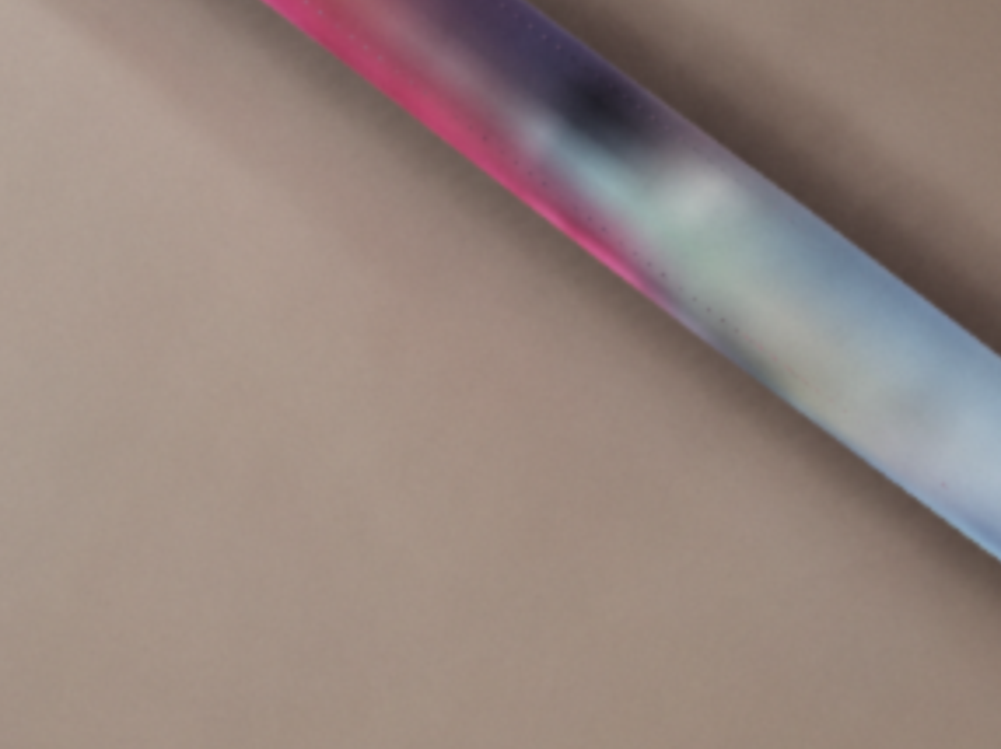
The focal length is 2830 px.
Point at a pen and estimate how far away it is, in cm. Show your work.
Pixel: (554, 145)
Endpoints: (568, 234), (664, 105)
Apparent span = sqrt((664 - 568)**2 + (234 - 105)**2) = 161 px
Actual span ~ 1.1 cm
Distance from the camera = focal length * actual span / apparent span = 2830 * 1.1 / 161 = 19.3 cm
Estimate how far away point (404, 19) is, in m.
0.19
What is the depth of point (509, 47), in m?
0.19
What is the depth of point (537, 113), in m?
0.19
